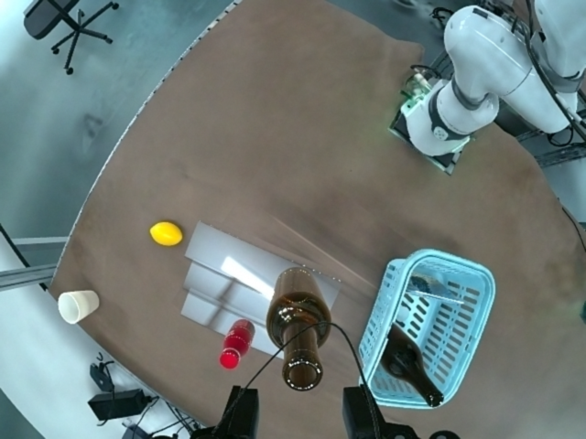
Operator check: the dark wine bottle at column 400, row 368 left or right of TCP?
=> right
Estimate the straight-line distance from the gripper tips to the light blue plastic basket at column 369, row 359. A rough figure will do. Write numbers in words.
=> fifteen inches
Moving forward 20 inches along where it's aimed, does the hand stay short of the dark wine bottle at column 400, row 368?
=> no
